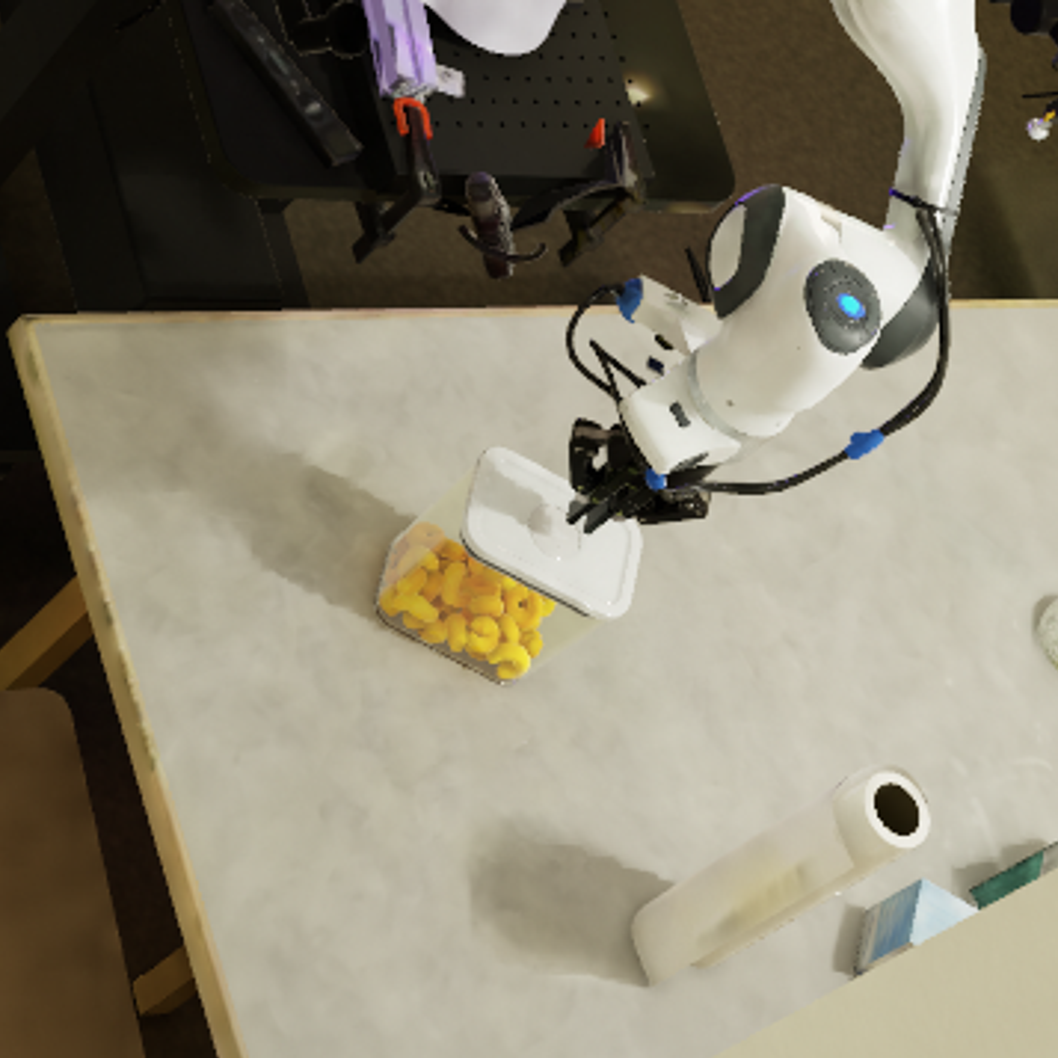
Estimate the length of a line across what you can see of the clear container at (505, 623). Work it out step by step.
Actual span ≈ 16.0 cm
Edge pixels: (411, 524), (539, 669)
Span in pixels = √((539 - 411)² + (669 - 524)²) = 193 px
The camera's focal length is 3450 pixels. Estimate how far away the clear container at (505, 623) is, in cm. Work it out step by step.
Depth = focal length × actual span / span in pixels = 3450 × 16.0 / 193 = 286.0 cm
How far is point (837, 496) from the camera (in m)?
3.21
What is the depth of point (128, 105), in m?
3.62
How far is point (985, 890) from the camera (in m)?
3.08
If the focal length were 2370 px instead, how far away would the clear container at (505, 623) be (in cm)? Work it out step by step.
Depth = focal length × actual span / span in pixels = 2370 × 16.0 / 193 = 196.5 cm
